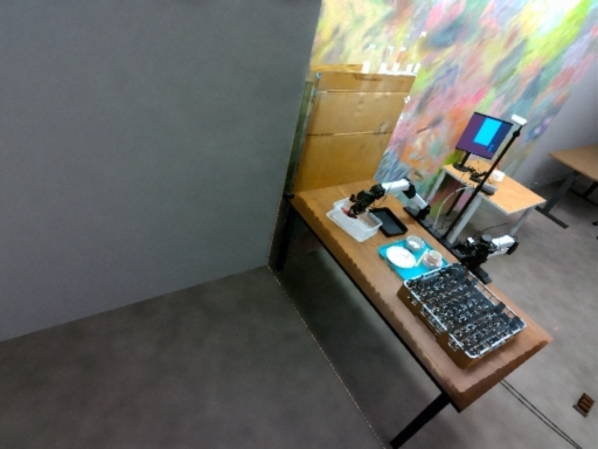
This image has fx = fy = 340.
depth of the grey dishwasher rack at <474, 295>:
1.99 m.
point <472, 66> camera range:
2.63 m.
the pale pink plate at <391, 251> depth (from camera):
2.20 m.
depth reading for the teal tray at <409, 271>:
2.10 m.
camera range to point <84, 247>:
1.92 m.
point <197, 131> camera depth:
1.82 m.
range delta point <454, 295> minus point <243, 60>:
0.28 m.
